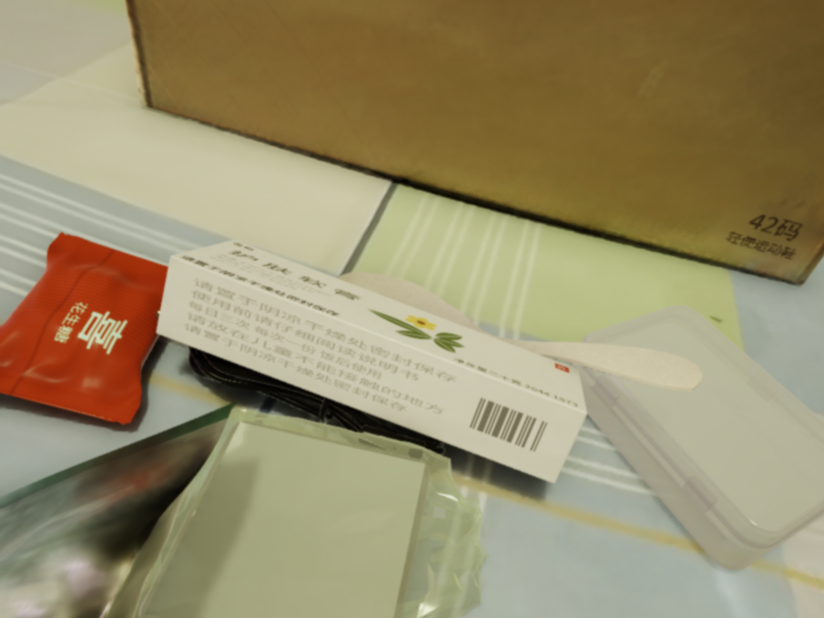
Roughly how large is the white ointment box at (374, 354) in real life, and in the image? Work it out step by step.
Real size ≈ 12.5 cm
Edges: (166, 275), (578, 431)
Size in pixels = √((578 − 166)² + (431 − 275)²) = 441 px
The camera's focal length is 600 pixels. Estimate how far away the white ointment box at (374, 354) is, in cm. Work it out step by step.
Depth = focal length × real size ÷ size in pixels = 600 × 12.5 ÷ 441 = 17.0 cm
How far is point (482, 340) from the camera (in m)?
0.195
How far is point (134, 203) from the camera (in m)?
0.244
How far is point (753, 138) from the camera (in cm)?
25.5
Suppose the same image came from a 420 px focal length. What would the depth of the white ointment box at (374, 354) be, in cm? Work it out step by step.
Depth = focal length × real size ÷ size in pixels = 420 × 12.5 ÷ 441 = 11.9 cm
